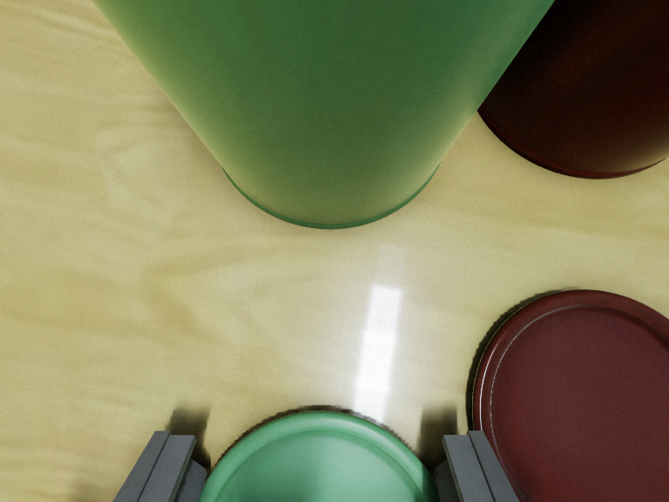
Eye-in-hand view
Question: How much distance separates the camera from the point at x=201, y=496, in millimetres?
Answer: I'd say 103 millimetres.

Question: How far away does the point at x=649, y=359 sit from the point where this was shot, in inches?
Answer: About 4.5 inches.

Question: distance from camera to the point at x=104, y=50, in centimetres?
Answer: Roughly 14.1 centimetres from the viewpoint.

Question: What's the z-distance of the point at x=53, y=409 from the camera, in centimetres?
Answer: Somewhere near 11.4 centimetres.

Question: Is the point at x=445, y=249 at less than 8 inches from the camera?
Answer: yes

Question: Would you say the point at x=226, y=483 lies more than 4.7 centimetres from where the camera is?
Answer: yes

